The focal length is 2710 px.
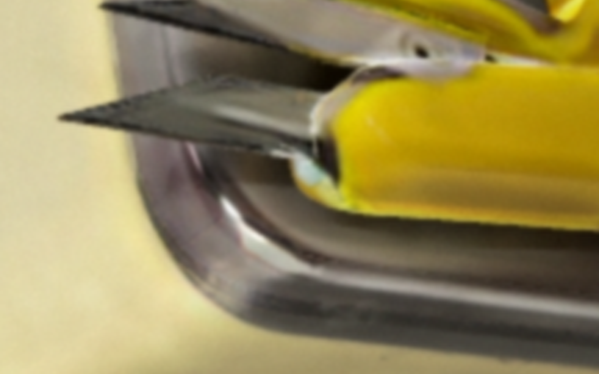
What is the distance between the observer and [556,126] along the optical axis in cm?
26.7

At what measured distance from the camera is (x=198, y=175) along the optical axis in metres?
0.259

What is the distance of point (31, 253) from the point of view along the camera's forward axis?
0.904 ft

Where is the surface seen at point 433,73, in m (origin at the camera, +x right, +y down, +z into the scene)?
(0.013, -0.011, 0.260)

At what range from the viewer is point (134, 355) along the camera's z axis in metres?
0.274

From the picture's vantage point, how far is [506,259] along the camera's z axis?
0.279m

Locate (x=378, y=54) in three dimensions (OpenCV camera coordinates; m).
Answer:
(0.008, -0.013, 0.268)

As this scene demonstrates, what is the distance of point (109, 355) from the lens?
0.901 ft

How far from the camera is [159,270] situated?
0.264m

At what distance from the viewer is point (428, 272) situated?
0.273 metres

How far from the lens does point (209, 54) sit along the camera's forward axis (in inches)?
10.42

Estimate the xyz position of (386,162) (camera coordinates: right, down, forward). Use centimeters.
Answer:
(0.8, -0.2, 25.5)
